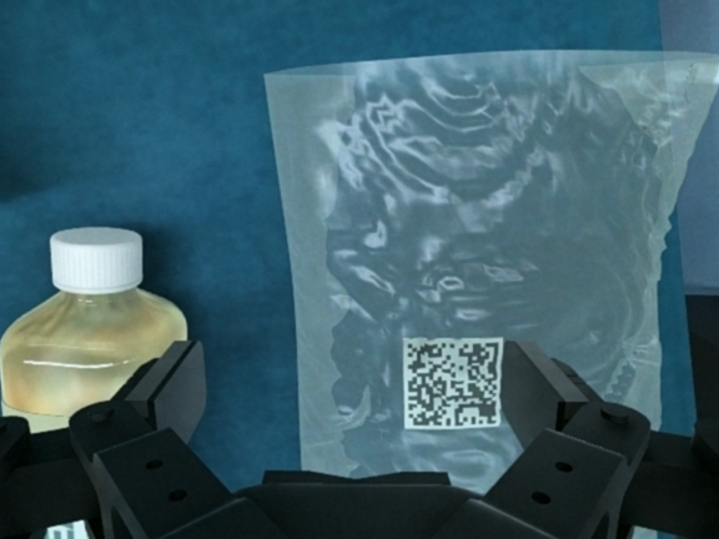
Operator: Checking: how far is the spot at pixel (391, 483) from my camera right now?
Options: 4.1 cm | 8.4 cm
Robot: 8.4 cm
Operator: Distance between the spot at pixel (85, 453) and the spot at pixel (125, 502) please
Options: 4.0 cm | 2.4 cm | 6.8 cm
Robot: 2.4 cm
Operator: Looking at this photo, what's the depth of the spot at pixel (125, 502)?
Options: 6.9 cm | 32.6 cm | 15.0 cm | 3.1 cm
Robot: 6.9 cm
